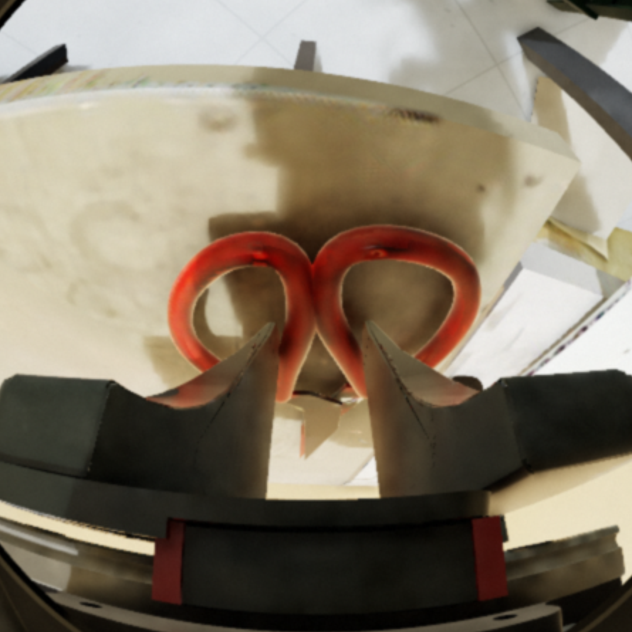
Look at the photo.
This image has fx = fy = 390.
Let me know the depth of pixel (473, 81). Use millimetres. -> Pixel (473, 81) sits about 618 millimetres away.
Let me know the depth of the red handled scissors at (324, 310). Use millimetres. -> The red handled scissors at (324, 310) sits about 122 millimetres away.
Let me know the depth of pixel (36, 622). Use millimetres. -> Pixel (36, 622) sits about 10 millimetres away.
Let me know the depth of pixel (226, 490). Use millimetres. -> Pixel (226, 490) sits about 79 millimetres away.
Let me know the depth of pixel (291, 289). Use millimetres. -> Pixel (291, 289) sits about 114 millimetres away.
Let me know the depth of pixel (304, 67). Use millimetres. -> Pixel (304, 67) sits about 484 millimetres away.
